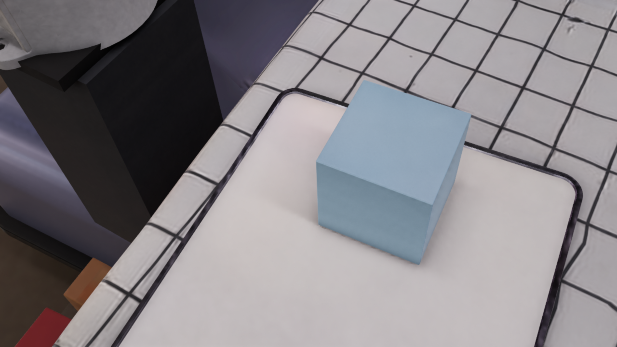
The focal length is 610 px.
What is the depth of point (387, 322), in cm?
35.9
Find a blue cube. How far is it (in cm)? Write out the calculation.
Location: (386, 129)
Edge pixels: (357, 240), (415, 96)
Size in pixels = √((415 - 357)² + (240 - 96)²) = 155 px
Real size ≈ 9.7 cm
Depth = focal length · real size / size in pixels = 610 · 9.7 / 155 = 38.2 cm
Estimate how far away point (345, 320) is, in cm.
36.1
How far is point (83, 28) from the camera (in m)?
0.492
